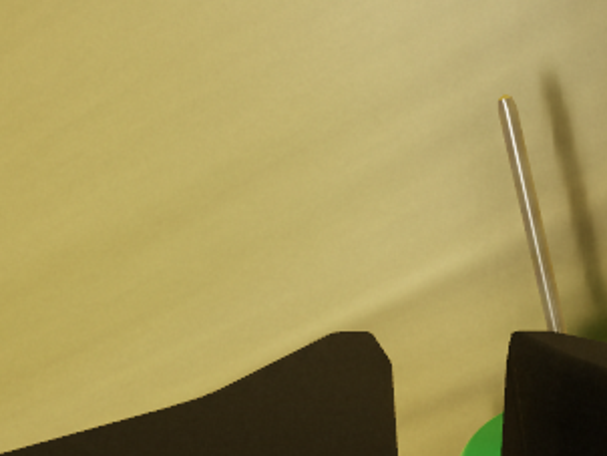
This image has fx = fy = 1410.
the surface at 89,326 camera depth: 187 millimetres.
the surface at 324,91 depth value: 167 millimetres.
the surface at 149,93 range from camera: 173 millimetres.
the surface at 390,344 to the surface at 149,93 dist: 43 millimetres.
the surface at 256,344 range from camera: 181 millimetres.
the surface at 390,344 distance from lens: 175 millimetres.
